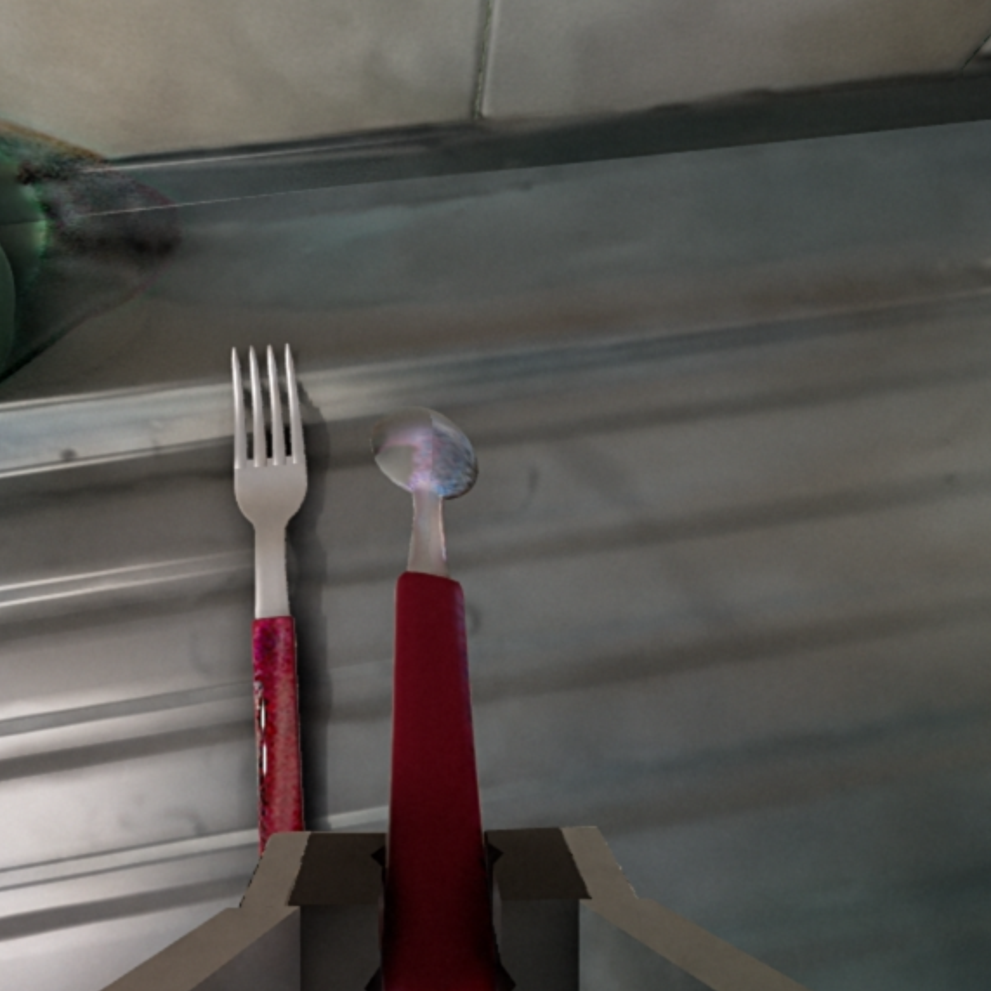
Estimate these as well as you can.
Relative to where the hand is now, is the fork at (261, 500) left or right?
left
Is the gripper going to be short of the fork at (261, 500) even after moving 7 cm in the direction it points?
yes
